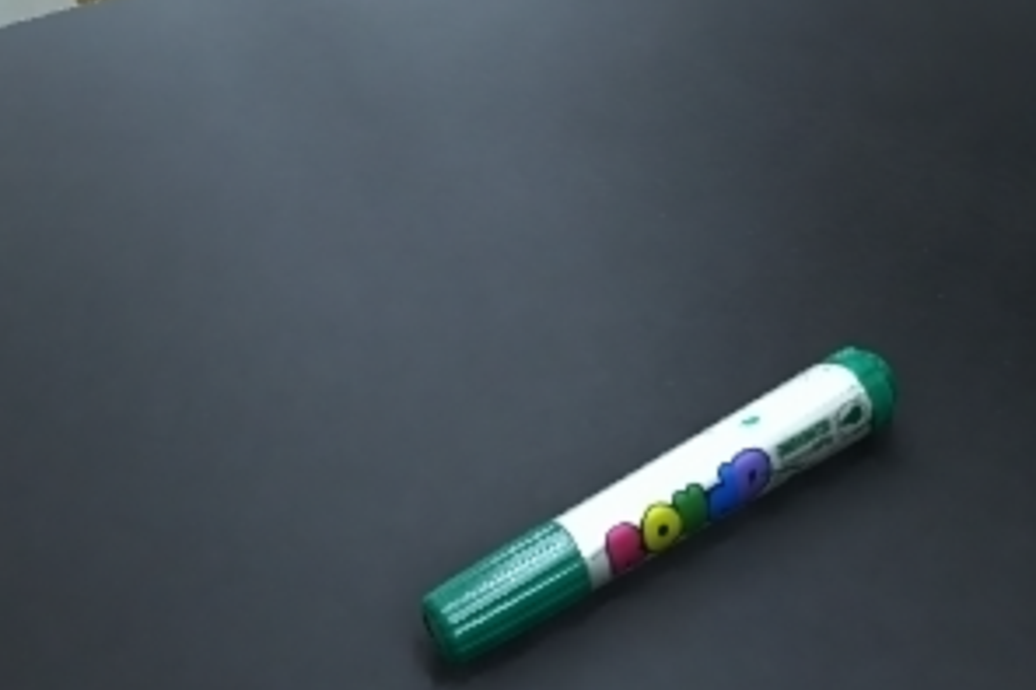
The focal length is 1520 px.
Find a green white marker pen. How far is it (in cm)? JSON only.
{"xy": [642, 530], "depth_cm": 31.3}
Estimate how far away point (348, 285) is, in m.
0.427
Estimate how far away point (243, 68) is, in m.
0.555
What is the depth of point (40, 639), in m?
0.325
